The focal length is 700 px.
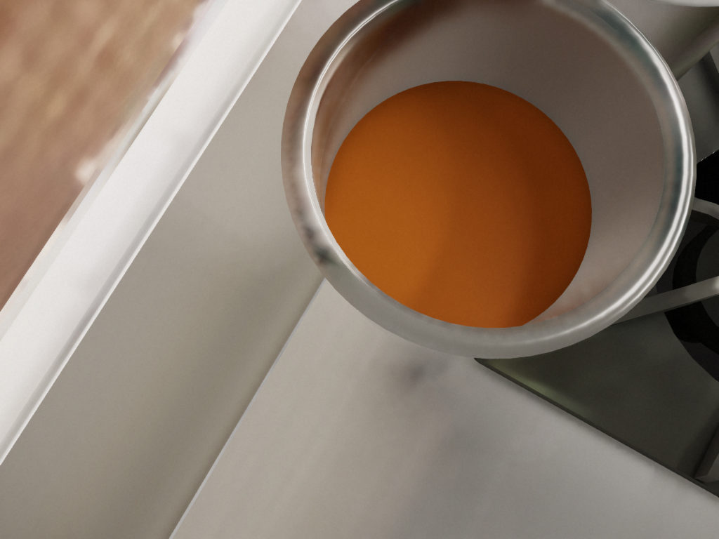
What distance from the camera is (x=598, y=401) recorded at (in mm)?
524

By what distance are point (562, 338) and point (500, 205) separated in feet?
0.46

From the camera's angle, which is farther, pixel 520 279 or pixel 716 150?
pixel 716 150

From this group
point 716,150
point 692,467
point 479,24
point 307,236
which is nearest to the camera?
point 307,236

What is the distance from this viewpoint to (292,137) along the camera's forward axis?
0.34 metres

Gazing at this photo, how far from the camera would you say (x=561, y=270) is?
17.18 inches

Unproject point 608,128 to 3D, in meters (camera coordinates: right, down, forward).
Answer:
(0.143, -0.081, 0.400)

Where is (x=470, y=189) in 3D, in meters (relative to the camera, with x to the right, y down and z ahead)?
(0.071, -0.051, 0.445)

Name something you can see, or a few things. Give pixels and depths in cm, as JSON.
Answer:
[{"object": "steel pot", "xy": [436, 139], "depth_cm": 45.1}]

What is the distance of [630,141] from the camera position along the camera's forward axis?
38.0 centimetres

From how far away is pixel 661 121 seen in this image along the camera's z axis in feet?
1.13

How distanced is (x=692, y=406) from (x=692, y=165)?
0.823 feet

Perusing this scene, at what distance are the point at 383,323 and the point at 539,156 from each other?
189 mm

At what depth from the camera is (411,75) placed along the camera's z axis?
44.0 cm

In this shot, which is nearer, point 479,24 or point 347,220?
point 479,24

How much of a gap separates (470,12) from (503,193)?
0.382 ft

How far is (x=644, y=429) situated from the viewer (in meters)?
0.52

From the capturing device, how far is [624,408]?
52.2 cm
